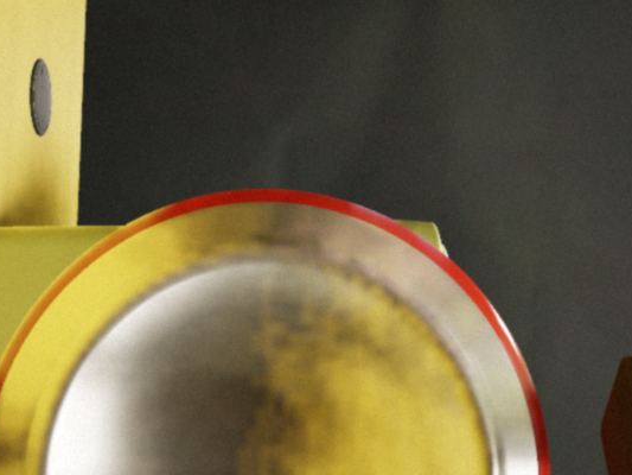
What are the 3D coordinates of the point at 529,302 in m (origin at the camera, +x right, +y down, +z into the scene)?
(0.306, 0.093, 1.250)

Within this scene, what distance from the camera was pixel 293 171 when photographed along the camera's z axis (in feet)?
3.945

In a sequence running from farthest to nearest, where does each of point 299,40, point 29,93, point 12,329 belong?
point 299,40
point 29,93
point 12,329

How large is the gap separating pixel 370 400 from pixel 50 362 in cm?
3.5

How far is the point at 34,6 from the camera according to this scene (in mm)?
647

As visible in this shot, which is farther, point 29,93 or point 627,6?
point 627,6

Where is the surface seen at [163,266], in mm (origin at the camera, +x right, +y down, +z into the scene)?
(-16, 3, 93)

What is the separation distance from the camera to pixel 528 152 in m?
1.214

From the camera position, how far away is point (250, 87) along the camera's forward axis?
46.32 inches

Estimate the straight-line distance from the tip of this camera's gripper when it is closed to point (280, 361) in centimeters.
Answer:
1.8

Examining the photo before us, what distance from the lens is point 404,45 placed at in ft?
3.850

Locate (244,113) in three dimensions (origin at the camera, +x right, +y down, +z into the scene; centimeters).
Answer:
(-9.7, -16.9, 118.2)

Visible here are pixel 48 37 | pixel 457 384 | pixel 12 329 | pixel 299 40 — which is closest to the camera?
pixel 457 384

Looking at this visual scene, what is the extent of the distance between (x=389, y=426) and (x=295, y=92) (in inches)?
43.43

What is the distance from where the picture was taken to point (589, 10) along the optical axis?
1182mm

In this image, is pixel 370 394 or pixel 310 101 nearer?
pixel 370 394

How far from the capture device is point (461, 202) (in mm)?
1223

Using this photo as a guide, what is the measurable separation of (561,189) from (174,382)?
46.97 inches

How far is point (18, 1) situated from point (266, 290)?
57.5cm

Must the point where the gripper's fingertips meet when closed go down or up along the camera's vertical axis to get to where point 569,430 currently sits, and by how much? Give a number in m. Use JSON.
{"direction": "down", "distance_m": 0.260}

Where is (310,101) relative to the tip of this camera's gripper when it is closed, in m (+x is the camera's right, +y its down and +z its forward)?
(-0.004, -0.204, 1.064)

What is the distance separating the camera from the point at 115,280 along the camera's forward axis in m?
0.095

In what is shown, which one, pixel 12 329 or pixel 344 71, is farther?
pixel 344 71

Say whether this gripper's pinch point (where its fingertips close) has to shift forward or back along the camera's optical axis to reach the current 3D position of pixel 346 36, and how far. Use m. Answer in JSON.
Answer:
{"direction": "forward", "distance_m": 1.054}

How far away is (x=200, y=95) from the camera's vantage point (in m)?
1.180

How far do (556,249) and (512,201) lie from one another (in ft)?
0.317

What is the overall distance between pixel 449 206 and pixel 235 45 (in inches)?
14.56
